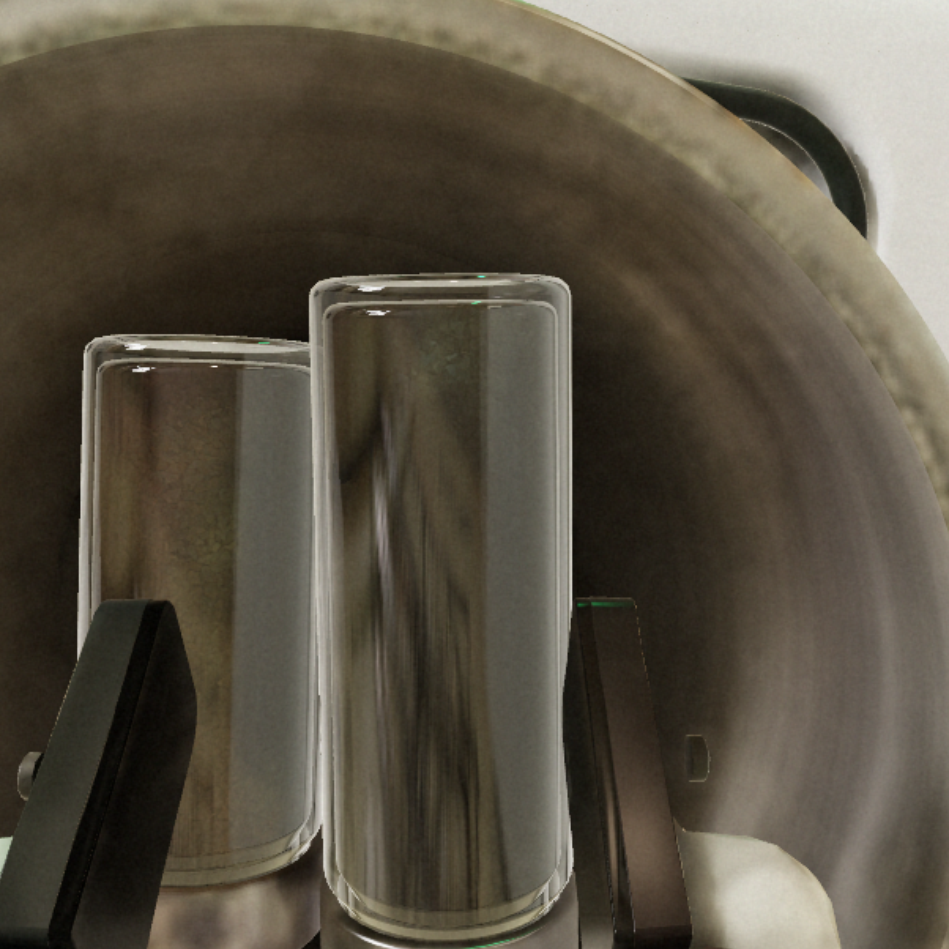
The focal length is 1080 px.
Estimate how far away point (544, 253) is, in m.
0.171
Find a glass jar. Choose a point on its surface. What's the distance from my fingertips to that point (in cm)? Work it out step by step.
Where the fingertips would meet: pixel (377, 639), depth ≈ 12.1 cm
Glass jar: pixel (437, 853), depth ≈ 15.6 cm
Forward = object depth - fingertip depth = 15.6 - 12.1 = 3.5 cm
Right of the fingertips ≈ 0.6 cm
Down from the fingertips ≈ 3.8 cm
Total distance = √(forward² + right² + down²) = √(3.5² + 0.6² + 3.8²) = 5.2 cm
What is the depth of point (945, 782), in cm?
13.2
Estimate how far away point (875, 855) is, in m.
0.143
